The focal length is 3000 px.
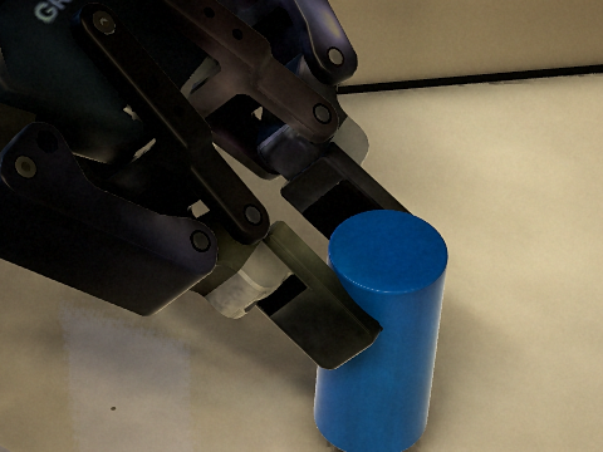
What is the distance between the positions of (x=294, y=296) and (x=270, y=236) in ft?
0.073

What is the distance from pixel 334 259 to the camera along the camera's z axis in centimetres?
73.5

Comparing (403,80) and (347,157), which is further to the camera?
(403,80)

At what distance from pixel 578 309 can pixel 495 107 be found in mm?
91

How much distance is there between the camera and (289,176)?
2.497ft

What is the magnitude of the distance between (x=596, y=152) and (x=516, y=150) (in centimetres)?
2.3

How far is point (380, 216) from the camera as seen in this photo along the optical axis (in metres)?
0.747

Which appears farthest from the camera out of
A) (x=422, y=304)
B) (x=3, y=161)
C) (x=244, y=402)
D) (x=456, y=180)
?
(x=456, y=180)

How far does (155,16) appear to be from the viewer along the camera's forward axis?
0.734m

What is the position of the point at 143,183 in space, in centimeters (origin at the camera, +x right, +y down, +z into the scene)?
(-3.8, -1.0, 72.7)

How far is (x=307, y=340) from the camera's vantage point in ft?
2.435

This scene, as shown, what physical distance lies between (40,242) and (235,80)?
7.4 cm

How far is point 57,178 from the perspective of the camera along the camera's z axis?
691mm

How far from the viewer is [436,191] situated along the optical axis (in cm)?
85.5

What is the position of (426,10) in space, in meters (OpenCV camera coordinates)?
(0.036, -0.063, 0.872)

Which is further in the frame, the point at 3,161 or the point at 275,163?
the point at 275,163

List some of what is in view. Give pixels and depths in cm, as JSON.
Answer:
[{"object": "cylindrical block", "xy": [388, 285], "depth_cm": 72.9}]

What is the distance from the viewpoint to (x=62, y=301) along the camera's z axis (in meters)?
0.825
